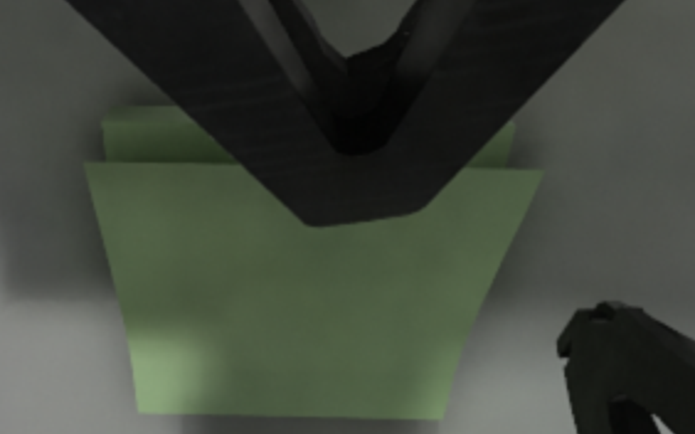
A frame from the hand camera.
which is nearer, the surface at column 555, row 181 or the surface at column 139, row 220 surface at column 139, row 220
Can you estimate how far the surface at column 139, row 220 is from the surface at column 45, row 331 (centimeters)? Just the number. 5.7
Tell me how far into the scene the surface at column 11, row 235 sits, measured from the camera. Answer in centimeters. Just the number. 12.7
Depth of the surface at column 178, row 321 from the viewer (centimeters)? Just the number. 12.9
the depth at the surface at column 45, row 331 (centimeters)? Just the number. 14.1
